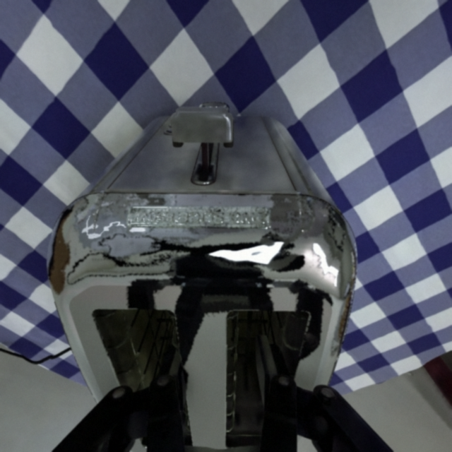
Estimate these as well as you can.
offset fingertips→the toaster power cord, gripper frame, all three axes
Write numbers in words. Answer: left by twenty-nine centimetres, then down by sixteen centimetres, then forward by nineteen centimetres
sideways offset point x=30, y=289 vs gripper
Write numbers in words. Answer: left by twenty-eight centimetres
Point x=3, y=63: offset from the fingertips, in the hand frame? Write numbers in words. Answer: left by twenty centimetres, then up by twenty-one centimetres, then forward by nine centimetres
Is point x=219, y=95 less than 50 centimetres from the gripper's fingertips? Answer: yes
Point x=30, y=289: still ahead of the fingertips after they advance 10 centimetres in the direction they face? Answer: yes
